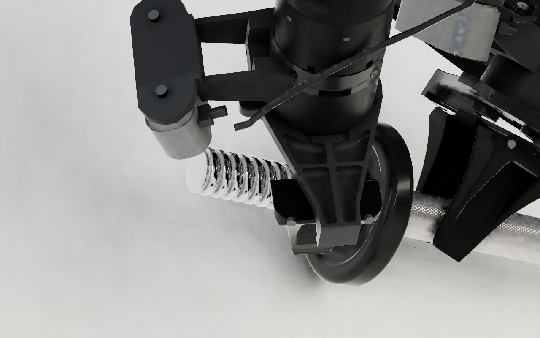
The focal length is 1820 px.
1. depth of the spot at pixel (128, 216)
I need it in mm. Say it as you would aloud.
One thousand two millimetres
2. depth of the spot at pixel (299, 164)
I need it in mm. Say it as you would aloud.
Nine hundred four millimetres
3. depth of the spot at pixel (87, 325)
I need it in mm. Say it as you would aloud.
Nine hundred forty-seven millimetres
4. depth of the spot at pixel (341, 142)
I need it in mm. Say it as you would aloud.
Nine hundred fifteen millimetres
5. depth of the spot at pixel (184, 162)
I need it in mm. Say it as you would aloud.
One thousand forty-four millimetres
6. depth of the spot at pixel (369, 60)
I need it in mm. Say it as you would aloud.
Eight hundred seventy-one millimetres
